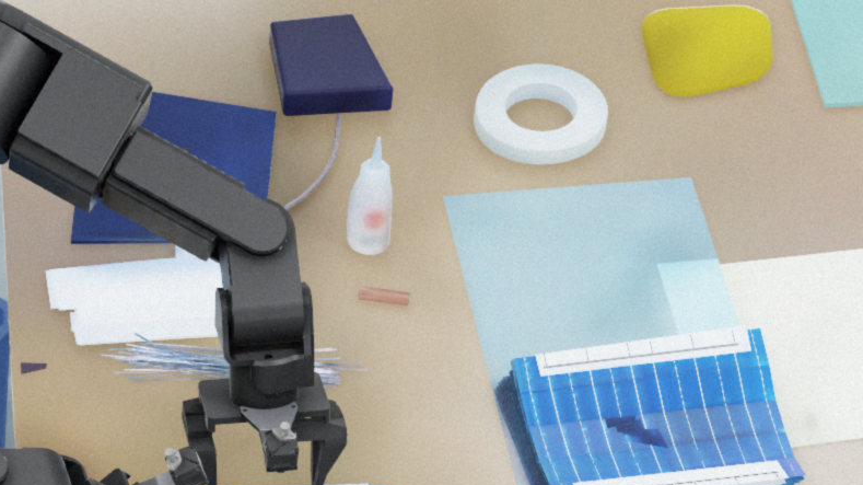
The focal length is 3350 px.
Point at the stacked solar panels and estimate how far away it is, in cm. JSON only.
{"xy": [586, 442], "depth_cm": 285.6}
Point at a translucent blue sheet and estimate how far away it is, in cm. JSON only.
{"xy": [671, 283], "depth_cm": 301.1}
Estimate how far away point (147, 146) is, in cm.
270.1
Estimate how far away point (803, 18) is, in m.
3.25
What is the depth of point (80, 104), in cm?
269.9
